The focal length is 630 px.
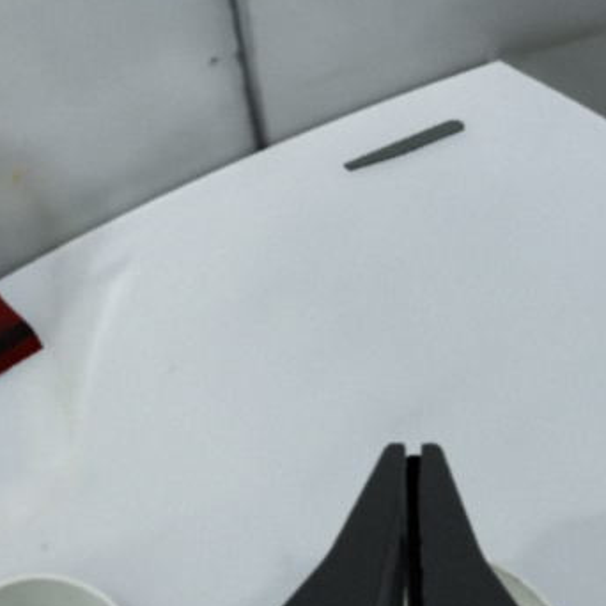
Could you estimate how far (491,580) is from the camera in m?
0.068

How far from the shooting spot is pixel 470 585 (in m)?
0.068

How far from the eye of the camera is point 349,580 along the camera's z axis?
0.235ft

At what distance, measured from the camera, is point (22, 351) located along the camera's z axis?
1.082 feet

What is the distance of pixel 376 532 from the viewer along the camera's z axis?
8.1 centimetres

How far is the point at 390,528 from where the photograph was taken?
82mm

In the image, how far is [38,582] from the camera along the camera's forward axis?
0.151m

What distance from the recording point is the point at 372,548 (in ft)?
0.254

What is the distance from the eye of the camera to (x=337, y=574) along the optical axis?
0.073 metres
